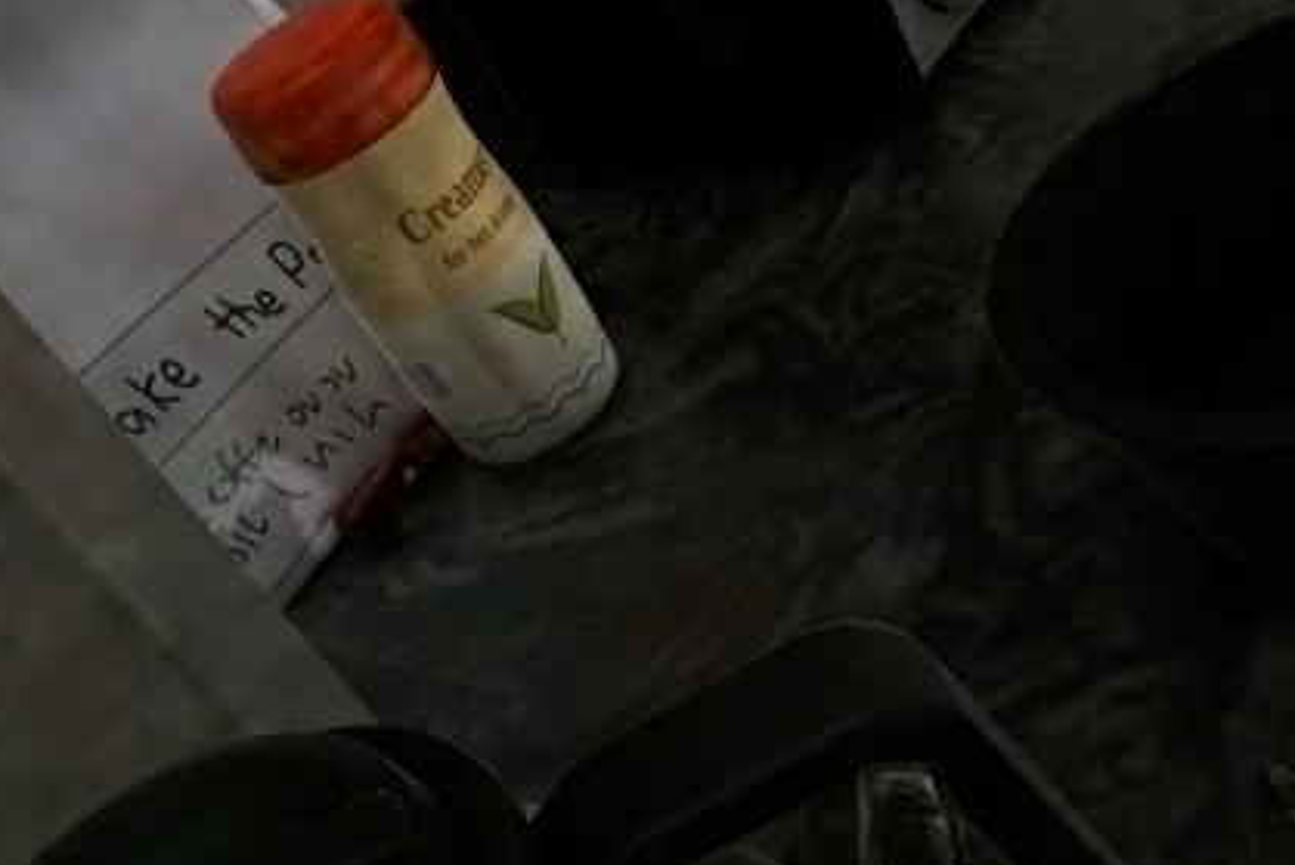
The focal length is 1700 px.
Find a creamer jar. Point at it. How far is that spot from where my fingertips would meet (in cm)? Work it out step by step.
Where the fingertips would meet: at (1086, 853), depth: about 17.0 cm
Creamer jar: at (506, 289), depth: about 61.5 cm
Ahead = object depth - fingertip depth = 61.5 - 17.0 = 44.5 cm
Right of the fingertips: about -11.5 cm
Down from the fingertips: about -13.4 cm
Straight-line distance = sqrt(ahead^2 + right^2 + down^2) = sqrt(44.5^2 + (-11.5)^2 + (-13.4)^2) = 47.9 cm
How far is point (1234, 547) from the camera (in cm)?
42.6
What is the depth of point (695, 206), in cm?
75.2
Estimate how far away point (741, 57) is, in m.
0.697
